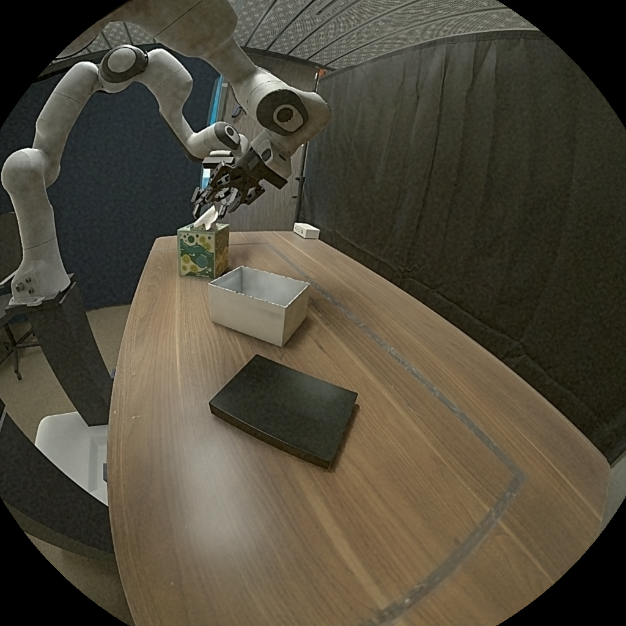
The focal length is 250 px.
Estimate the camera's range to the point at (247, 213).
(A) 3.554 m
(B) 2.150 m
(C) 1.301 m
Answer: (B) 2.150 m
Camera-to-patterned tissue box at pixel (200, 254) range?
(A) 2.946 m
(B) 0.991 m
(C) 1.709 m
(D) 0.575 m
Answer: (D) 0.575 m
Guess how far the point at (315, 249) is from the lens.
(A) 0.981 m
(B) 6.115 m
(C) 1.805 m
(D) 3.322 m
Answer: (A) 0.981 m
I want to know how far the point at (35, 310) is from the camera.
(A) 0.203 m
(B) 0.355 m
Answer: (B) 0.355 m
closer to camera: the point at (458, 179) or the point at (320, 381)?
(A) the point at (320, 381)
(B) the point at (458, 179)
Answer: (A) the point at (320, 381)
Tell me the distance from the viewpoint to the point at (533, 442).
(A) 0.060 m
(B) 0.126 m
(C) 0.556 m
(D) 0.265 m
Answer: (D) 0.265 m
